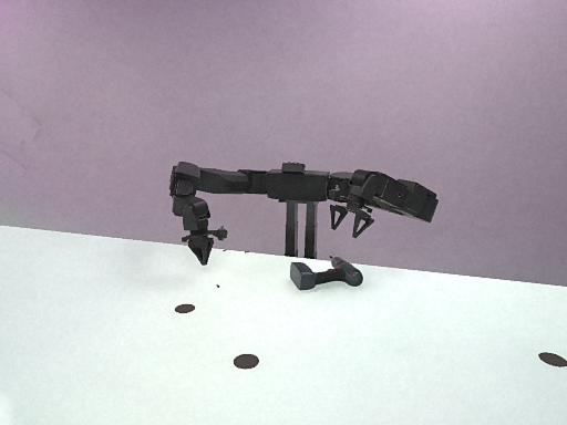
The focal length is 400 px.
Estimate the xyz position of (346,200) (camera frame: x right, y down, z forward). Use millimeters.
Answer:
(193, -36, 1247)

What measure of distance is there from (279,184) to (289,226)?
254 mm

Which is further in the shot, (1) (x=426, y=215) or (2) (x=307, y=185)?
(2) (x=307, y=185)

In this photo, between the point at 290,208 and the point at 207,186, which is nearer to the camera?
the point at 207,186

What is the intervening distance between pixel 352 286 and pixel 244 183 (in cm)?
68.4

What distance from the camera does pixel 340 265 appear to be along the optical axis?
1.29 m

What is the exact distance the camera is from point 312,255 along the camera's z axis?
1895mm

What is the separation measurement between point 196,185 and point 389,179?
65.5cm

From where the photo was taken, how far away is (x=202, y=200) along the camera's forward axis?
1271mm

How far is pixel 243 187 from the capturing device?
169.9 cm

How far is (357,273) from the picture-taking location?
4.046 ft

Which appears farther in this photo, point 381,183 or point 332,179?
point 332,179

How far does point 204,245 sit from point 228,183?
1.444 ft

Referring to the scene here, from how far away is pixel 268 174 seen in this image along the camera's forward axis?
1.72m

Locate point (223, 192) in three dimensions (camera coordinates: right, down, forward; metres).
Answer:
(-0.245, -0.083, 1.639)

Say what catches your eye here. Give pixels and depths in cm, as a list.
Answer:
- dark cordless drill [353, 277]: 122.9 cm

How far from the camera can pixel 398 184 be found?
4.285ft

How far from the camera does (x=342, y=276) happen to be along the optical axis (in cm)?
124.7
